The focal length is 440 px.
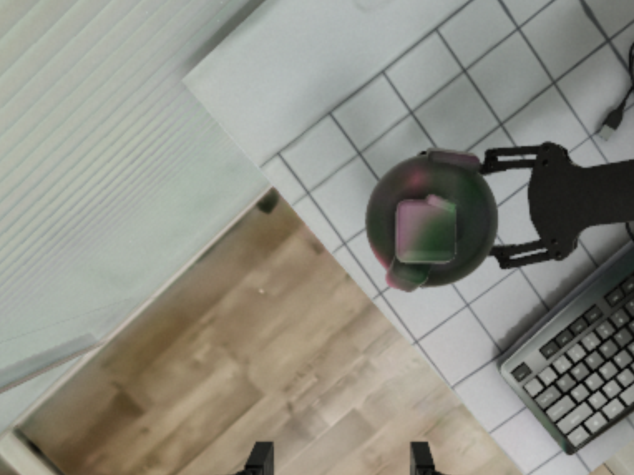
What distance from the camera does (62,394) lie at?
1350mm

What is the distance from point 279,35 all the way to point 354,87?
0.094m

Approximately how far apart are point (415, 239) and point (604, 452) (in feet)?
1.363

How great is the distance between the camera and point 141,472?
1334 mm

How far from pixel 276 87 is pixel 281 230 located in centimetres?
78.8

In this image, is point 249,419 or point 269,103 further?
point 249,419

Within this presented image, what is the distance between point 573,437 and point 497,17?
455 mm

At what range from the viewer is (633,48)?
422 millimetres

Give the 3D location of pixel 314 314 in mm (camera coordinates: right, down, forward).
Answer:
(-1, 224, 1253)

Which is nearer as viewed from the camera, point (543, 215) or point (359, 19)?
point (543, 215)

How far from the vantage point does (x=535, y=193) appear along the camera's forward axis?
0.323 metres

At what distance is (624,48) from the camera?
43.5cm

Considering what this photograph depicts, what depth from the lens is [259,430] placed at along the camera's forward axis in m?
1.287

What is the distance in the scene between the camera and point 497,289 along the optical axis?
460 millimetres

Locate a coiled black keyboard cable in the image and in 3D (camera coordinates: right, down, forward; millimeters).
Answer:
[606,130], at (302, -111, 431)

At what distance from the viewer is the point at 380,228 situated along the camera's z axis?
0.281m

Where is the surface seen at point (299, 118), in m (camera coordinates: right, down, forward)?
(-0.015, -0.125, 0.478)
